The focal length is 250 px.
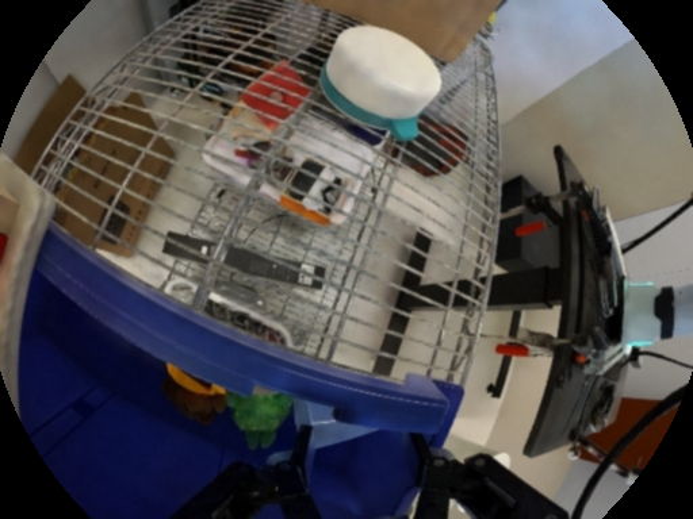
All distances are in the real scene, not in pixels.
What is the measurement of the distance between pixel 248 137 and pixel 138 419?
23.24 inches

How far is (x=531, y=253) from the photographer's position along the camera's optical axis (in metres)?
1.084

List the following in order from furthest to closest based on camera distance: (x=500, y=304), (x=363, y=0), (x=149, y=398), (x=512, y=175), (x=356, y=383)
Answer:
1. (x=512, y=175)
2. (x=500, y=304)
3. (x=363, y=0)
4. (x=149, y=398)
5. (x=356, y=383)

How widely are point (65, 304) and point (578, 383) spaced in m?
0.697

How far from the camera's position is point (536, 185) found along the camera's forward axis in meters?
1.189

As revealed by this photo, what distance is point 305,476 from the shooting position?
87 mm

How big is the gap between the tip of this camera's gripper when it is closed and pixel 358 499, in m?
0.084

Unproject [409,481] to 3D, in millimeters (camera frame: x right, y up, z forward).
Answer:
(43, -152, 119)

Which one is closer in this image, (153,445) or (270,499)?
(270,499)

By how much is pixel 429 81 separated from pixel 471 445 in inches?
52.32

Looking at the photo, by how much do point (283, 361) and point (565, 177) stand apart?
1.825ft

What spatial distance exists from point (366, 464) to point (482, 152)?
148.9 cm

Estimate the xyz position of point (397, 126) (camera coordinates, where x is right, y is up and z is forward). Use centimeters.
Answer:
(5.1, 13.4, 22.4)

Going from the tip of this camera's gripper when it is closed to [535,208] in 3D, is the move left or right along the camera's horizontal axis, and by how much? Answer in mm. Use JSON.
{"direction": "right", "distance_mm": 362}

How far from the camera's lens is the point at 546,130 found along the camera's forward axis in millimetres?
833

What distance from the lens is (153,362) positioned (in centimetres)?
13.9

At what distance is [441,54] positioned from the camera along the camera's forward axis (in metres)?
0.300

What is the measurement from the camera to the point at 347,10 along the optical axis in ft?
0.842

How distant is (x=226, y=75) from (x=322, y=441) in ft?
2.772

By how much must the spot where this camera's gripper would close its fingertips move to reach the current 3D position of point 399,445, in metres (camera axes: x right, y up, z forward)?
(0.031, -0.026, 0.015)

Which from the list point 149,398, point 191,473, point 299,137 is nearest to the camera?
point 191,473

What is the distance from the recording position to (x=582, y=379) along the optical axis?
279mm

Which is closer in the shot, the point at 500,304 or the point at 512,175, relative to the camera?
the point at 500,304

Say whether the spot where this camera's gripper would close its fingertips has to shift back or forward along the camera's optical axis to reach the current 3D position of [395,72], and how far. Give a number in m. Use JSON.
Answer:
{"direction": "forward", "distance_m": 0.053}

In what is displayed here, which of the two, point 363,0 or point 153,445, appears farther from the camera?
point 363,0

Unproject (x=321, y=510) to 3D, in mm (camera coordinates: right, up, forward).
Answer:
(-18, -177, 113)

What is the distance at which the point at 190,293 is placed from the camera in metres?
0.552
